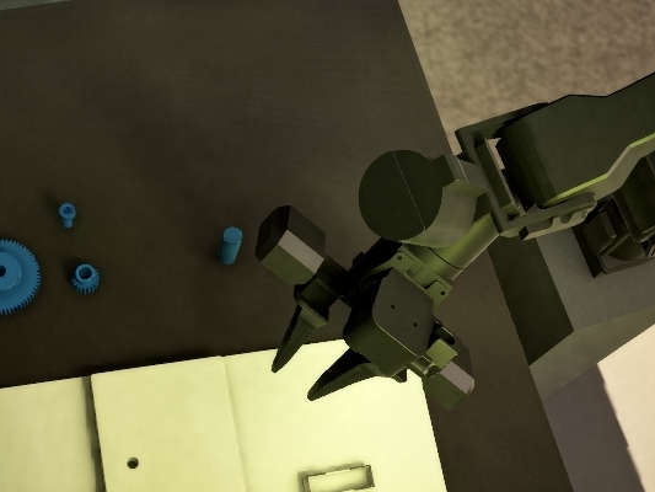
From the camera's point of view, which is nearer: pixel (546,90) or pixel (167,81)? The nearer to the camera, of pixel (546,90) and pixel (167,81), is pixel (167,81).
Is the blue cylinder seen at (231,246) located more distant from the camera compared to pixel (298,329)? yes
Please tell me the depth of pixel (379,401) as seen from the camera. The distance between the lens and pixel (379,401) is 0.995 m.
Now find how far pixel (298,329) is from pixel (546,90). The distance from pixel (546,90) to pixel (298,329) is 1.426 m.
